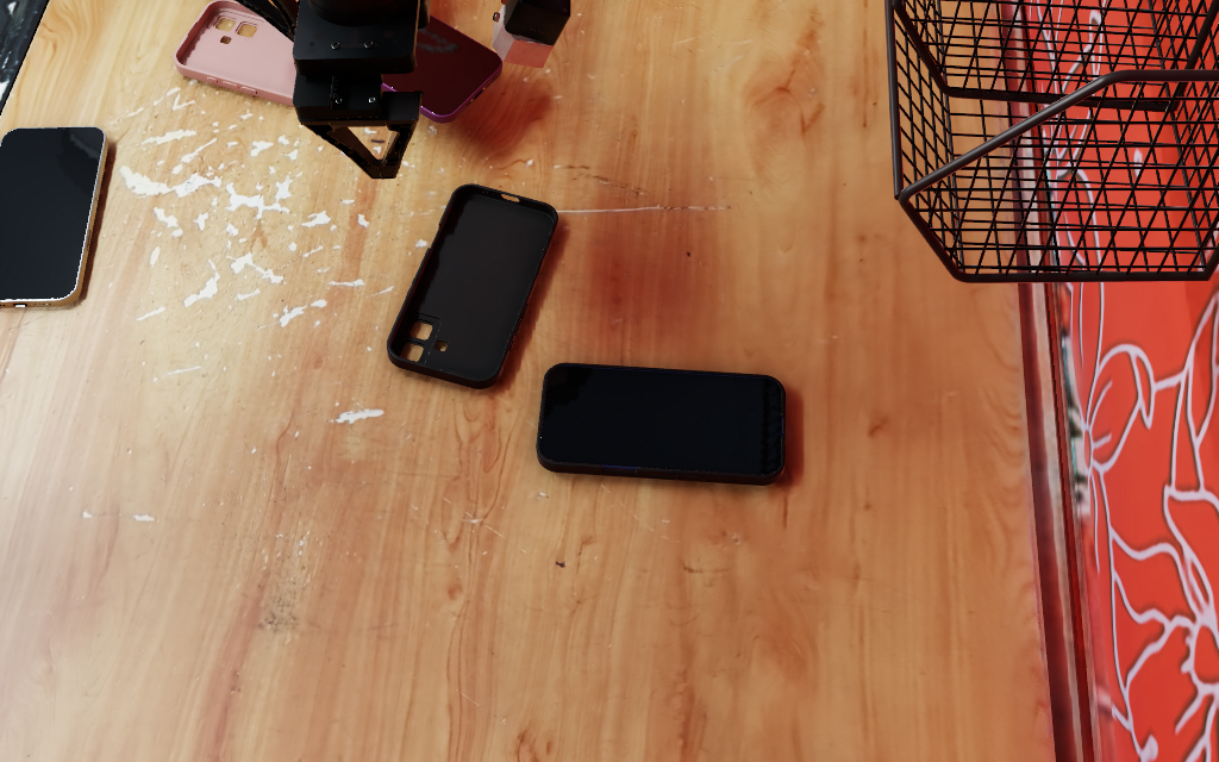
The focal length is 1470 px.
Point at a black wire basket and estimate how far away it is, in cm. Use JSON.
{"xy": [1056, 106], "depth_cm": 54.9}
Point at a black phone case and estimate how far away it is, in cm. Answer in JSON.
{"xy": [488, 293], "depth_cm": 95.4}
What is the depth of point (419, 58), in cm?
100.5
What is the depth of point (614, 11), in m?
1.10
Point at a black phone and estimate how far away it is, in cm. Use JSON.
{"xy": [731, 438], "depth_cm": 88.8}
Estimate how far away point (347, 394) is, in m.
0.91
